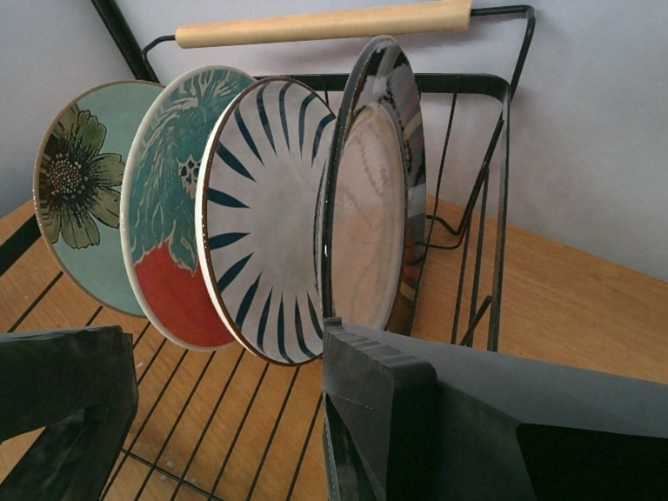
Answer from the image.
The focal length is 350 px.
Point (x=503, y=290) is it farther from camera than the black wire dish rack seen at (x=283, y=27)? Yes.
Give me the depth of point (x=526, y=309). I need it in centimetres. Approx. 31.9cm.
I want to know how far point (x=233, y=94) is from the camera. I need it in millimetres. Approx. 260mm.
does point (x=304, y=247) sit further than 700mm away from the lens No.
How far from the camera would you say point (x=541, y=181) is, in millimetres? Approx. 330mm.
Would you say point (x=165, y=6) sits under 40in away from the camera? Yes.
